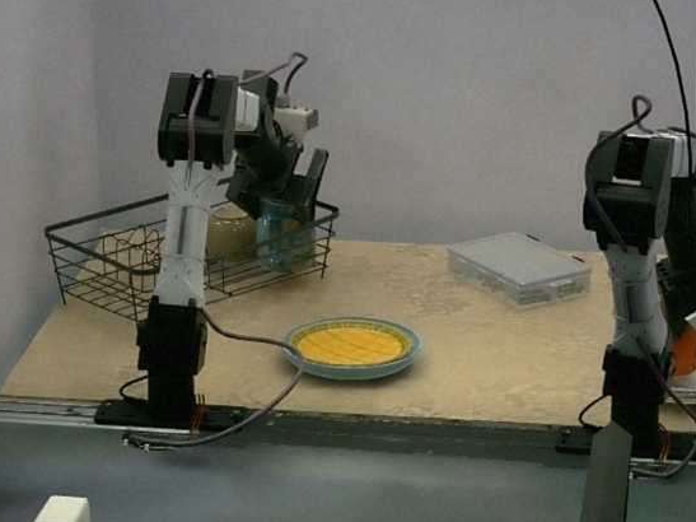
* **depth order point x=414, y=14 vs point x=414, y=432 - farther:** point x=414, y=14
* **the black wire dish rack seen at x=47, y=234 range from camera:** 3.6 meters
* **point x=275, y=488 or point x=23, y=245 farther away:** point x=23, y=245
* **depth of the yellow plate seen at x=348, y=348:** 3.5 meters
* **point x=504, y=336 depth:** 3.5 meters
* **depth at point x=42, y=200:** 3.7 meters
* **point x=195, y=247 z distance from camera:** 3.2 meters
